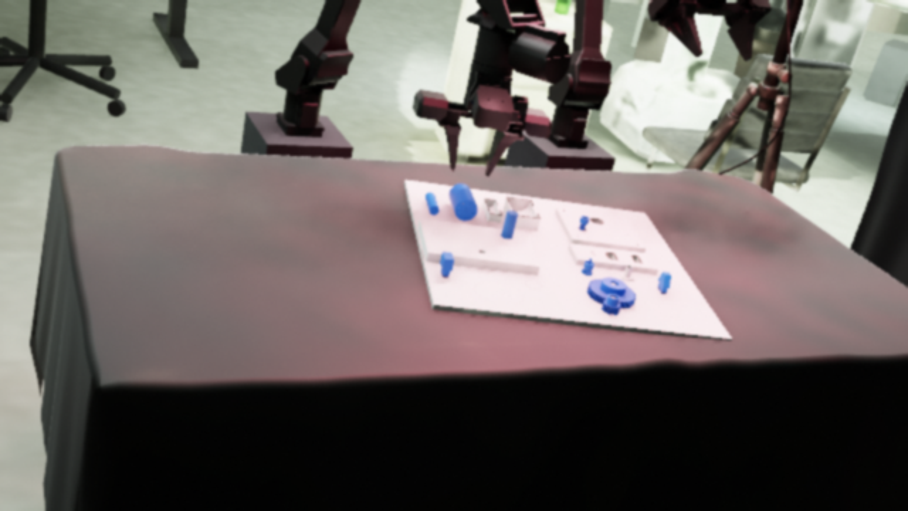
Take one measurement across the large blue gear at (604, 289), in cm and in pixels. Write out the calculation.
Actual span ≈ 6.3 cm
Endpoints: (587, 286), (635, 297)
Apparent span = √((635 − 587)² + (297 − 286)²) = 49 px
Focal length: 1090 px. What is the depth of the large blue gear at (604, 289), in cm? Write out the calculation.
Depth = focal length × actual span ÷ apparent span = 1090 × 6.3 ÷ 49 = 140.1 cm
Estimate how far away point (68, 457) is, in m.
1.147
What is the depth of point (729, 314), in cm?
143.9
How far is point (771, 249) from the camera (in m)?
1.686
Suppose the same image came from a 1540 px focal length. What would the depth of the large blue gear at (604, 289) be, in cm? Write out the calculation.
Depth = focal length × actual span ÷ apparent span = 1540 × 6.3 ÷ 49 = 198.0 cm
